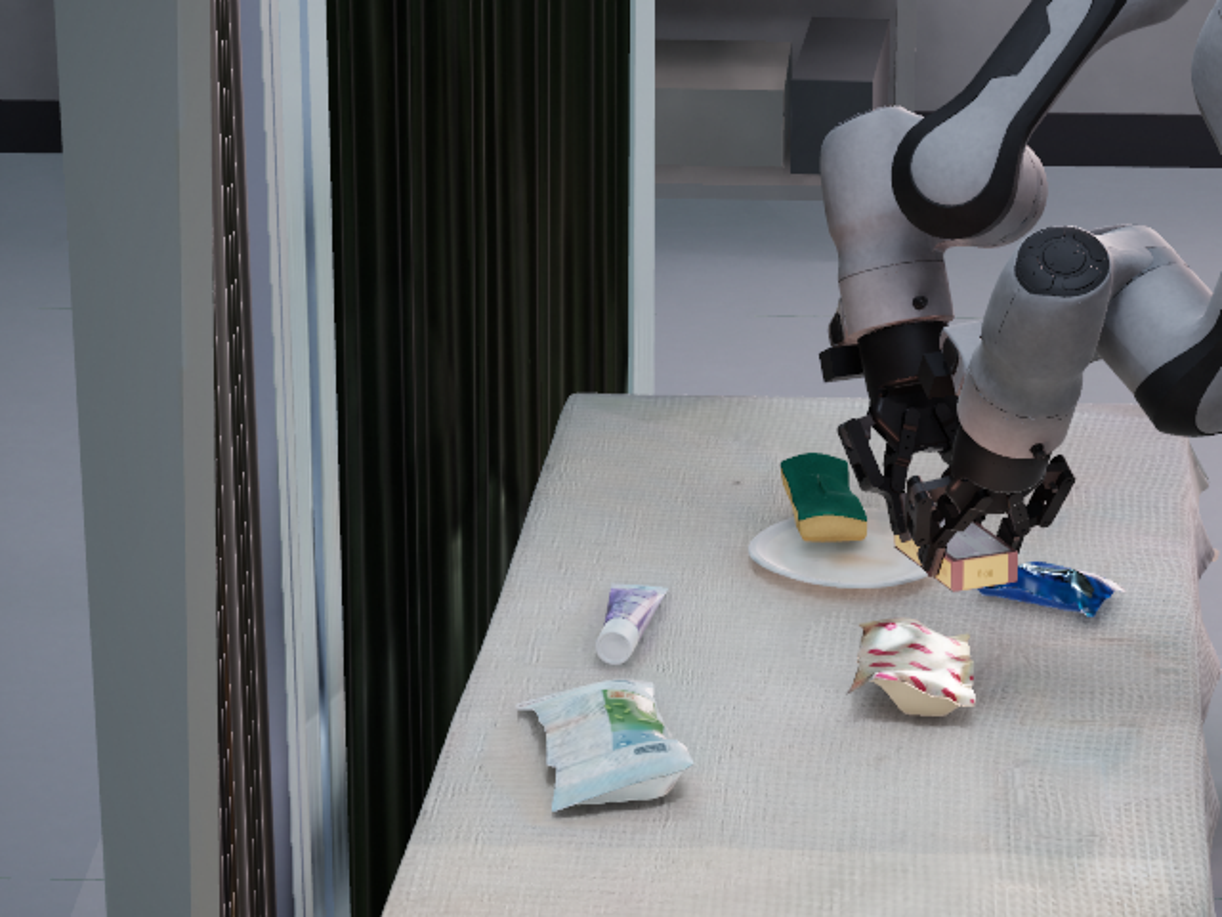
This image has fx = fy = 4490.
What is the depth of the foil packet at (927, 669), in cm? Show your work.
Real size ≈ 9.6 cm
Edges: (857, 656), (973, 678)
Apparent size = √((973 − 857)² + (678 − 656)²) = 118 px
Depth = focal length × real size ÷ apparent size = 4490 × 9.6 ÷ 118 = 365.3 cm
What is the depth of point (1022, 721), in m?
3.586
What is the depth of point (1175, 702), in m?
3.618
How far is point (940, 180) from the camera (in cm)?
351.3
